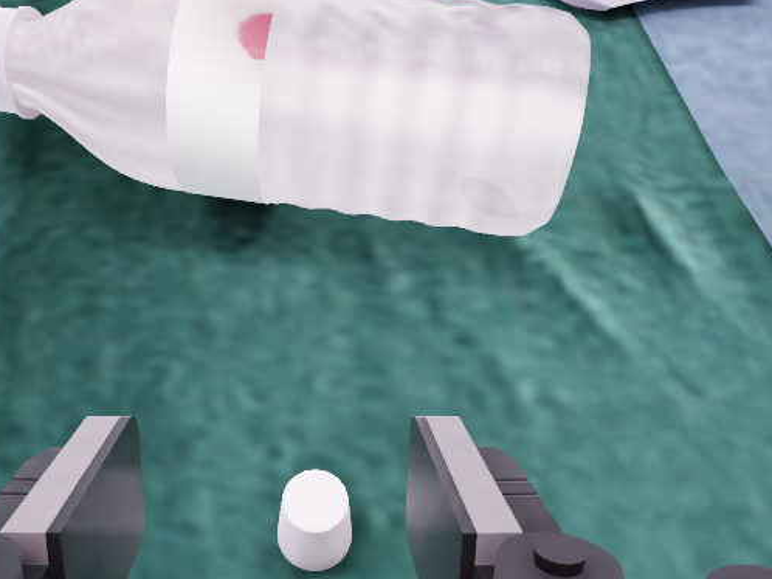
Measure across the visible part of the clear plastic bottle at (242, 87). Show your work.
Real span ≈ 17.1 cm
Edges: (9, 61), (581, 127)
Span in pixels = sqrt((581 - 9)^2 + (127 - 61)^2) = 576 px
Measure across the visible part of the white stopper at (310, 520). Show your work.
Real span ≈ 1.7 cm
Edges: (279, 520), (349, 520)
Span in pixels = 349 - 279 = 70 px
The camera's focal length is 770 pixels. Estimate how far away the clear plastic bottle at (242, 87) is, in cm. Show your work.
Depth = focal length * real span / span in pixels = 770 * 17.1 / 576 = 22.9 cm
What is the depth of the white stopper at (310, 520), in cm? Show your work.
Depth = focal length * real span / span in pixels = 770 * 1.7 / 70 = 18.7 cm
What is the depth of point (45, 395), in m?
0.229
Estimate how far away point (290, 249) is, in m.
0.256
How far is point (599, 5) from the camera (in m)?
0.314
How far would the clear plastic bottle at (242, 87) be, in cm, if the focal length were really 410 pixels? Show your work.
Depth = focal length * real span / span in pixels = 410 * 17.1 / 576 = 12.2 cm
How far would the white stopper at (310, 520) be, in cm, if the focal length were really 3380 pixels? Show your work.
Depth = focal length * real span / span in pixels = 3380 * 1.7 / 70 = 82.1 cm
